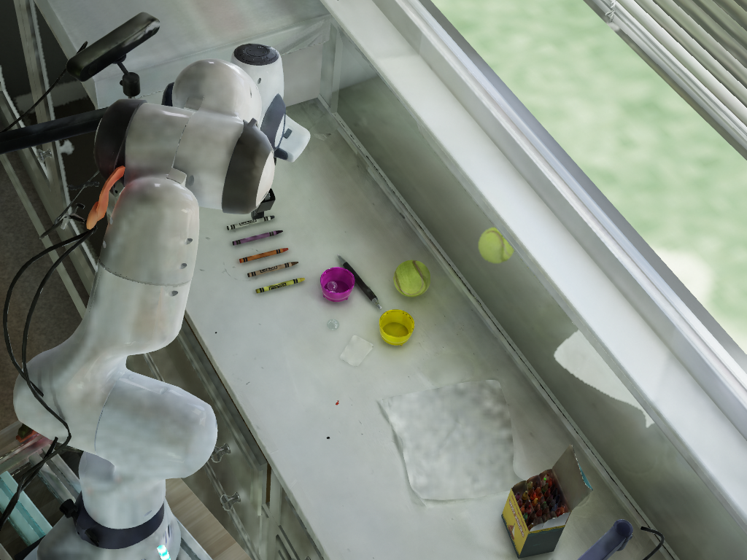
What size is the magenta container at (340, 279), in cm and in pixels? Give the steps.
Real span ≈ 6.1 cm
Edge pixels: (337, 266), (337, 301)
Span in pixels = 301 − 266 = 35 px
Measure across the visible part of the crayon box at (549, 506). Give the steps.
Real span ≈ 8.6 cm
Edge pixels: (528, 478), (564, 527)
Span in pixels = √((564 − 528)² + (527 − 478)²) = 61 px
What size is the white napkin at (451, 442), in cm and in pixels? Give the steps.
Real span ≈ 18.3 cm
Edge pixels: (403, 454), (512, 429)
Span in pixels = √((512 − 403)² + (454 − 429)²) = 112 px
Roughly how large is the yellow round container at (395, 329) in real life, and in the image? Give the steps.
Real span ≈ 6.1 cm
Edge pixels: (387, 342), (403, 310)
Span in pixels = √((403 − 387)² + (342 − 310)²) = 36 px
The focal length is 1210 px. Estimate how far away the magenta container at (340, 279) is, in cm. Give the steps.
Distance from the camera = focal length × real span / span in pixels = 1210 × 6.1 / 35 = 210.9 cm
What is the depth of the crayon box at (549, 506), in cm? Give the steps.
Distance from the camera = focal length × real span / span in pixels = 1210 × 8.6 / 61 = 170.6 cm
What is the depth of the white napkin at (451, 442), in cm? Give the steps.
Distance from the camera = focal length × real span / span in pixels = 1210 × 18.3 / 112 = 197.7 cm
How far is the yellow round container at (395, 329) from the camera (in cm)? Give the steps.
Distance from the camera = focal length × real span / span in pixels = 1210 × 6.1 / 36 = 205.0 cm
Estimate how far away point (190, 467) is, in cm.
143.8
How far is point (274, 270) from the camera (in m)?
2.077
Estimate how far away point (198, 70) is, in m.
1.483
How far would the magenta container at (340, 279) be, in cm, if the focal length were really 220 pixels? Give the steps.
Distance from the camera = focal length × real span / span in pixels = 220 × 6.1 / 35 = 38.3 cm
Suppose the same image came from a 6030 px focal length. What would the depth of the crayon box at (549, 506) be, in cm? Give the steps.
Distance from the camera = focal length × real span / span in pixels = 6030 × 8.6 / 61 = 850.1 cm
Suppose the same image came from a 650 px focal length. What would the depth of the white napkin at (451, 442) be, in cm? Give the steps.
Distance from the camera = focal length × real span / span in pixels = 650 × 18.3 / 112 = 106.2 cm
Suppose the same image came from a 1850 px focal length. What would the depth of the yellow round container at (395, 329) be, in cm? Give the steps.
Distance from the camera = focal length × real span / span in pixels = 1850 × 6.1 / 36 = 313.5 cm
